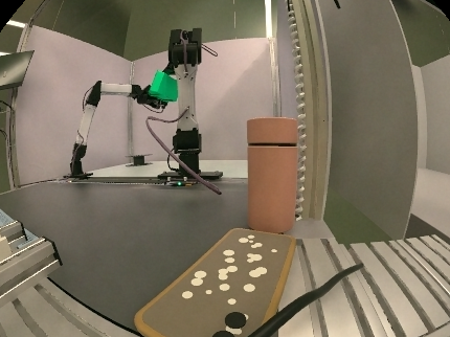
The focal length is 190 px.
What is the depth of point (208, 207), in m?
0.312
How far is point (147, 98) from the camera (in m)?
0.853
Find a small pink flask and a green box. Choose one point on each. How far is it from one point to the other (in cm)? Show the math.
Small pink flask: at (276, 134), depth ≈ 18.7 cm
Green box: at (170, 84), depth ≈ 79.7 cm
Gap across the image ≈ 54.9 cm
Depth gap = 79.7 − 18.7 = 61.0 cm
Total distance = √(gap across the image² + depth gap²) = √(54.9² + 61.0²) = 82.1 cm
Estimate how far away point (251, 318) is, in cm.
8.7
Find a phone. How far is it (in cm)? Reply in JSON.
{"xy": [181, 318], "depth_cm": 8.6}
